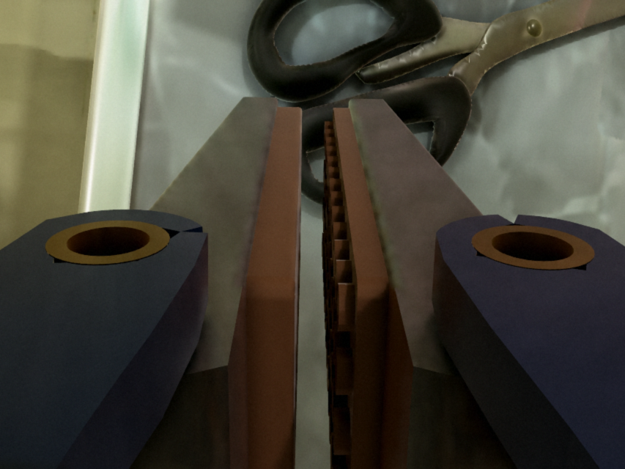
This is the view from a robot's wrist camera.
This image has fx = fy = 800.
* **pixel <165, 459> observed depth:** 38 millimeters
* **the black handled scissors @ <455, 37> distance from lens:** 289 millimeters
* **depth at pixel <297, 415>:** 271 millimeters
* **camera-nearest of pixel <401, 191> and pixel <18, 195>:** pixel <401, 191>
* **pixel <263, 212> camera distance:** 61 millimeters
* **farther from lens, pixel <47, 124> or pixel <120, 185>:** pixel <47, 124>
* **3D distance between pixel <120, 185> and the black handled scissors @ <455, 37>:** 130 millimeters
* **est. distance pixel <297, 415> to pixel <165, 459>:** 238 millimeters
